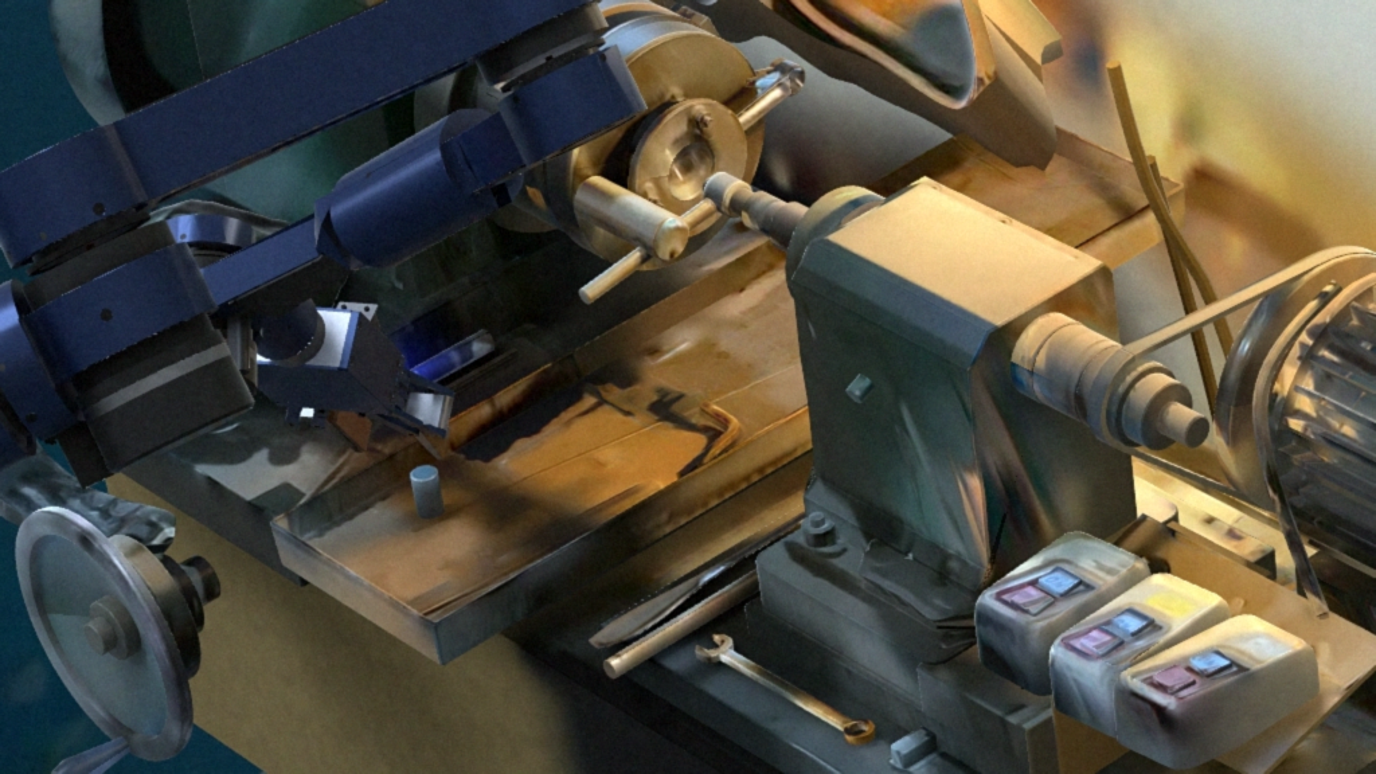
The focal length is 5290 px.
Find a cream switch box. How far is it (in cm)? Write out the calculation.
Position in the image: (1261, 699)
Opposite edges: (1118, 740), (1309, 645)
Apparent size = √((1309 − 1118)² + (740 − 645)²) = 213 px
Actual size ≈ 12.3 cm
Distance from the camera = focal length × actual size / apparent size = 5290 × 12.3 / 213 = 305.5 cm
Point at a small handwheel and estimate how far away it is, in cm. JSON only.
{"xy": [85, 593], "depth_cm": 359.0}
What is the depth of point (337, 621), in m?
3.646
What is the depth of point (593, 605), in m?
3.476
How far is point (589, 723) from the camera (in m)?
3.419
